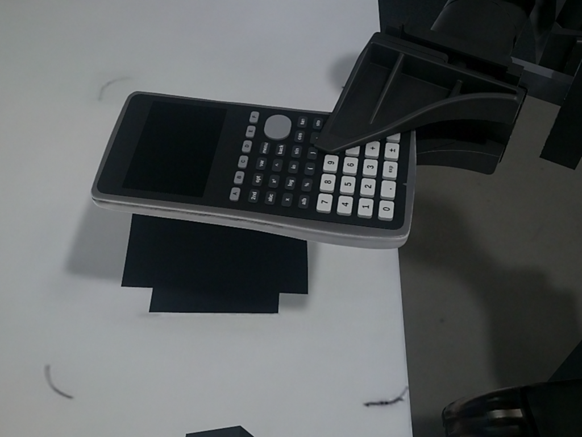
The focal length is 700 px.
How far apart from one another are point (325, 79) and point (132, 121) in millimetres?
311

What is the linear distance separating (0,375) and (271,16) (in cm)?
45.3

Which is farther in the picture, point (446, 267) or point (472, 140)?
point (446, 267)

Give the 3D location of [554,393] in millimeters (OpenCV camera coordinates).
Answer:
(276, 183, 735)

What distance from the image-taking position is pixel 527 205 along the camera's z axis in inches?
61.24

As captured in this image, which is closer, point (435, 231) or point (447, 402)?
point (447, 402)

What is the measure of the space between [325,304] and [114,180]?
8.67 inches

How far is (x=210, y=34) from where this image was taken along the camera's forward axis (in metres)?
0.74

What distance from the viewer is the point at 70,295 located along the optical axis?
56.3 centimetres

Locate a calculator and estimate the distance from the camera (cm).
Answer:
[298, 196], 40.2 cm

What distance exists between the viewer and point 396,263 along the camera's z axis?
584 millimetres

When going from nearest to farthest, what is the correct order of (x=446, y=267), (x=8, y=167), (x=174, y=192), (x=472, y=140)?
(x=174, y=192), (x=472, y=140), (x=8, y=167), (x=446, y=267)

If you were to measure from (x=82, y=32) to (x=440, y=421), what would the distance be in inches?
36.31

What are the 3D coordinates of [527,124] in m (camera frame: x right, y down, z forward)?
(0.571, -0.227, 1.693)

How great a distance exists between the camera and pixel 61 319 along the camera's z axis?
0.55 meters

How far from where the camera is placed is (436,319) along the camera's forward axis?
54.88 inches

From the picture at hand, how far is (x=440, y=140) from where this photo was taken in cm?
45.4

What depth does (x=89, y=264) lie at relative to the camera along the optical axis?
57.9cm
